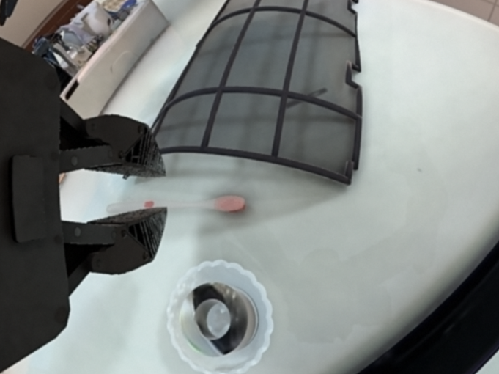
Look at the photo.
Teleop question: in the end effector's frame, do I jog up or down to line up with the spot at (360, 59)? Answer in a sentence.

In the tool frame, pointing straight at the spot at (360, 59) requires the gripper to move up.

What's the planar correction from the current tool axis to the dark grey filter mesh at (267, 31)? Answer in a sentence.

In the gripper's frame, pointing the fingers straight at the dark grey filter mesh at (267, 31) calls for a shift of 2.9 in to the right and 6.1 in up.

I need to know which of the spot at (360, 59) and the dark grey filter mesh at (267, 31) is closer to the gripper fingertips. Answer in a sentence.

The dark grey filter mesh at (267, 31) — that one's closer.

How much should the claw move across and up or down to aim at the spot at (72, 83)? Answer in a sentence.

You'd go 8.5 in to the left and 6.2 in up.

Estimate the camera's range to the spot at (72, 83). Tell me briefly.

Around 12.7 in.

